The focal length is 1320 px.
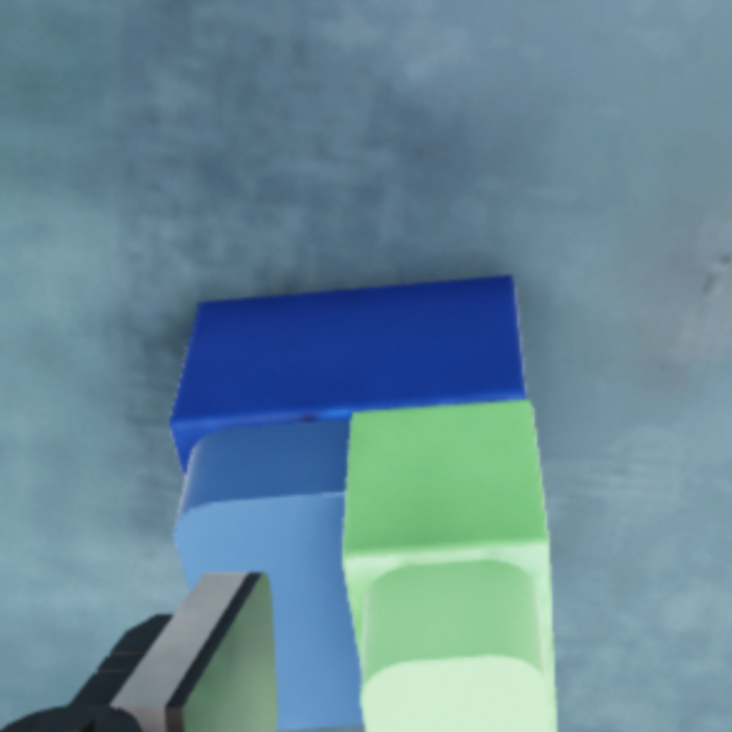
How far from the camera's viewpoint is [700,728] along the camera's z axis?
1.133 feet

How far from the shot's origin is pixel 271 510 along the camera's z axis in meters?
0.223

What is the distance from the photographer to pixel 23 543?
0.312 metres

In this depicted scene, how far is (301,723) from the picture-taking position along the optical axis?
25.6 cm

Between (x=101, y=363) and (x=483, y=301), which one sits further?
(x=101, y=363)

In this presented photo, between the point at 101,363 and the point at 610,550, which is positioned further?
the point at 610,550

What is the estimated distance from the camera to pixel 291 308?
263 mm

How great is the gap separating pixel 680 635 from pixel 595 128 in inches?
5.60

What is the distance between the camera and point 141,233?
26.1 cm

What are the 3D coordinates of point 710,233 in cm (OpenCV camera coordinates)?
(6.8, -2.6, 25.6)

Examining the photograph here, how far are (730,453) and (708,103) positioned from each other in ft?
0.281

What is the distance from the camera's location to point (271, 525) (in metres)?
0.225

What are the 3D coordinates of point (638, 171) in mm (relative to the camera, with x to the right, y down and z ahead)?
(52, -37, 248)

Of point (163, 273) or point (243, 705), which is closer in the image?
point (243, 705)

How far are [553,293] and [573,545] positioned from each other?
0.234 feet

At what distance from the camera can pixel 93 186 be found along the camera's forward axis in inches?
10.05

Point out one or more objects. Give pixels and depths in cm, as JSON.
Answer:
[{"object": "green toy block", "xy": [453, 590], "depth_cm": 19.9}]

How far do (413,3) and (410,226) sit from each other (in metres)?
0.045
